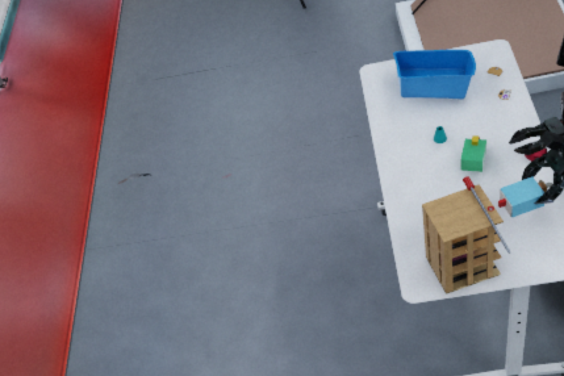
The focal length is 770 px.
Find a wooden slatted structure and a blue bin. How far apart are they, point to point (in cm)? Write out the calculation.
Wooden slatted structure: at (459, 230), depth ≈ 222.1 cm
Blue bin: at (422, 83), depth ≈ 290.1 cm
Offset across the image ≈ 58.1 cm
Depth offset = 290.1 − 222.1 = 68.0 cm
Straight-line distance = √(offset across the image² + depth offset²) = √(58.1² + 68.0²) = 89.4 cm
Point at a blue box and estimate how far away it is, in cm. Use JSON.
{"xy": [512, 201], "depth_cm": 227.8}
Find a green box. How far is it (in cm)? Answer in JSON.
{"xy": [470, 153], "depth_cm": 267.8}
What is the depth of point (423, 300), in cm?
241.1
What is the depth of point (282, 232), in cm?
374.9
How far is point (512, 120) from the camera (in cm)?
280.9
